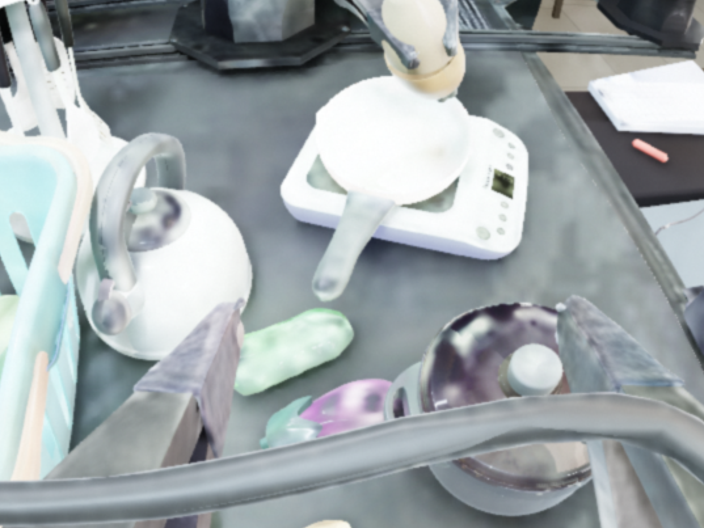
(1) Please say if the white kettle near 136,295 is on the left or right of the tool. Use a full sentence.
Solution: To bring the tool in line with the white kettle near 136,295, nudge it left.
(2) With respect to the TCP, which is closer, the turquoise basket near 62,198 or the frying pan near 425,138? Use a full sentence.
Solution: Between the turquoise basket near 62,198 and the frying pan near 425,138, the closer to the fingers is the turquoise basket.
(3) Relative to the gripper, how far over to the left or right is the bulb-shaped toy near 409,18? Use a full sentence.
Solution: The lateral shift required before the jaws line up with the bulb-shaped toy near 409,18 is 9mm to the right.
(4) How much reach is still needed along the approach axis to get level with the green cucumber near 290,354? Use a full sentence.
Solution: The gripper's remaining advance to be level with the green cucumber near 290,354 is 113mm.
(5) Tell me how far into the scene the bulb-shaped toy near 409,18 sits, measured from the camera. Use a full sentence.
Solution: The range from the camera to the bulb-shaped toy near 409,18 is 254mm.
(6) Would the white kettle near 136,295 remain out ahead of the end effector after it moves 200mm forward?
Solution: no
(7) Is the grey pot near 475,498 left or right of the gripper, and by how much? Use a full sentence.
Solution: The left/right gap between the gripper fingers and the grey pot near 475,498 measures 46mm to the right.
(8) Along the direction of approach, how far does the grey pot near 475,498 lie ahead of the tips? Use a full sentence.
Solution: The approach depth from the fingertips to the grey pot near 475,498 is about 26mm.
